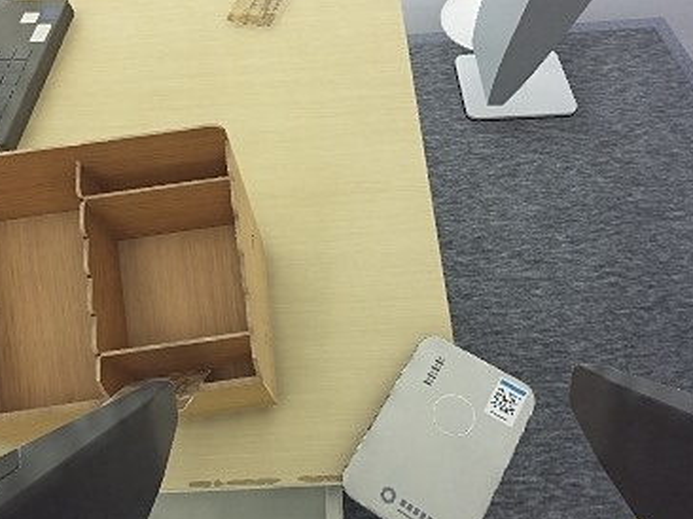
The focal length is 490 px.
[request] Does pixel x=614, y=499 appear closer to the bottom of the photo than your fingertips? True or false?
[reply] True.
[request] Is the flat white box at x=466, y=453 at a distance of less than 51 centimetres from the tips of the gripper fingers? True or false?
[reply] True.
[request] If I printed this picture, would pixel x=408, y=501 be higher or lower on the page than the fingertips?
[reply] Lower.
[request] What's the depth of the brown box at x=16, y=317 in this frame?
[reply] 33.9 centimetres.
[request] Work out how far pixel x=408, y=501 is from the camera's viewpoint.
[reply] 30.3 centimetres.
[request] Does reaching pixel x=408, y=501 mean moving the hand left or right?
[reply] Right.
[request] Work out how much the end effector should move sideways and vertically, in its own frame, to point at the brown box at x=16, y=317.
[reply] 22.1 centimetres left, then 6.4 centimetres down.
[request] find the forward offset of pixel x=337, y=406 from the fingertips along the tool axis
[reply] 21.4 centimetres.
